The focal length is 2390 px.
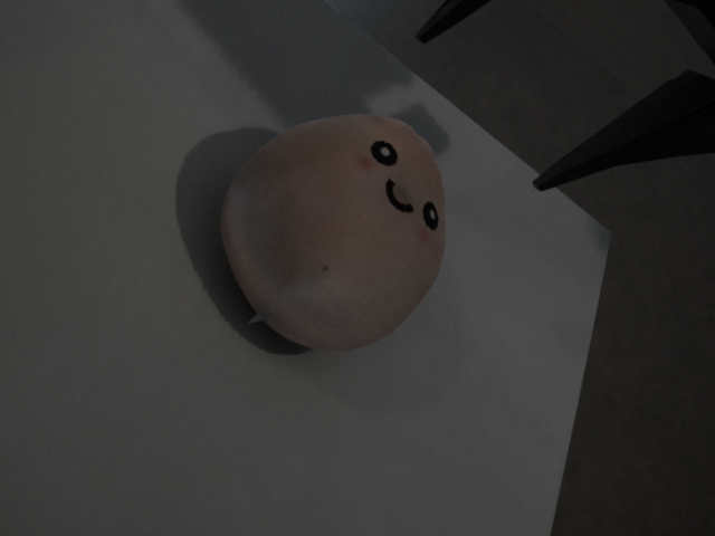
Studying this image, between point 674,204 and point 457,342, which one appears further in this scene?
point 674,204

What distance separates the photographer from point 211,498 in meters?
0.889

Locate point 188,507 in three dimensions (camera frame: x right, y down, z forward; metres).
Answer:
(-0.062, 0.088, 0.880)

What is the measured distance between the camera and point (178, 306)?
0.916 metres

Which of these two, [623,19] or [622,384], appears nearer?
[622,384]

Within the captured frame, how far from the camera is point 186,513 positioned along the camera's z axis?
2.882ft

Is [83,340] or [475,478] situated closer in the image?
[83,340]

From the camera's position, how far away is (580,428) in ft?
7.248

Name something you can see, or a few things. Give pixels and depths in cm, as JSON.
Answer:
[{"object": "pink dumpling toy", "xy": [333, 194], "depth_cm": 90.2}]

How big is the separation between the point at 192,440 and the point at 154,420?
0.059 feet

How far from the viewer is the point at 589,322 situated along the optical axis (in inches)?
42.37

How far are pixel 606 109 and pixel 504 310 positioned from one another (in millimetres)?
1413

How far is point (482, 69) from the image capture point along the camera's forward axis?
232.1 cm

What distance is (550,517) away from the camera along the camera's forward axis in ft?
3.307

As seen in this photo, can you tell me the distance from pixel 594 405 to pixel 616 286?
147 mm

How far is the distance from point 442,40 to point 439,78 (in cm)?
4.7

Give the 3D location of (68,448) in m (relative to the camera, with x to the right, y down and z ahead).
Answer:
(-0.103, 0.065, 0.855)

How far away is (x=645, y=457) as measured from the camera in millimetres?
2255
